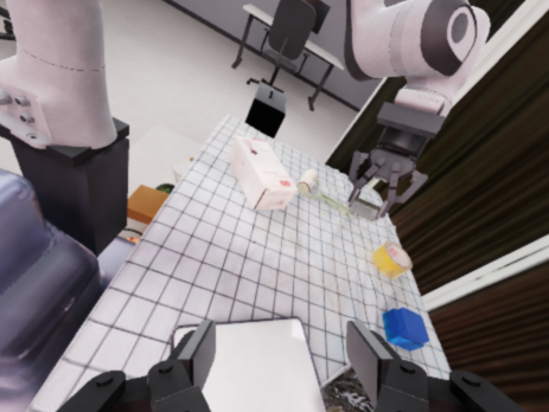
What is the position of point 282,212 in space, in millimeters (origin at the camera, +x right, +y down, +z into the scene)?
(20, 23, 628)

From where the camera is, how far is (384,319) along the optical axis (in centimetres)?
51.1

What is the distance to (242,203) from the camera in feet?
1.910

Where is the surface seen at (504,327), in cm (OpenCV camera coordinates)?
(71.6, 38.6, 71.3)

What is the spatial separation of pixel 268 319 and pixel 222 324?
82 mm

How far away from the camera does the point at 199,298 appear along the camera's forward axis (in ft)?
1.213

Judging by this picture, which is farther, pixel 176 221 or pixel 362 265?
pixel 362 265

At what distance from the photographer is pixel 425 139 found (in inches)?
16.30

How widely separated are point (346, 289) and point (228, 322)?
11.89 inches

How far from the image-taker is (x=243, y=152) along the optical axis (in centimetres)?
60.8

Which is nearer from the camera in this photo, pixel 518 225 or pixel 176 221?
pixel 176 221

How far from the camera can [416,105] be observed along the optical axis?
0.366 metres

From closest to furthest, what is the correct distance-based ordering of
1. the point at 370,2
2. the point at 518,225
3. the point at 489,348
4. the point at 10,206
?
1. the point at 10,206
2. the point at 370,2
3. the point at 489,348
4. the point at 518,225

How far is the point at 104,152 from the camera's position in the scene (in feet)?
1.648

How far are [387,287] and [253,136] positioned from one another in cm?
64.3

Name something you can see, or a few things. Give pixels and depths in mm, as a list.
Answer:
- yellow tape roll [391, 252]: 685 mm
- lint roller [305, 180]: 709 mm
- blue block [410, 329]: 457 mm
- white lamp box [249, 161]: 584 mm

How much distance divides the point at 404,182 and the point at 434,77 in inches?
31.52

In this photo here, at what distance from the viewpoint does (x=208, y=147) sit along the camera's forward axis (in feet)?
2.242
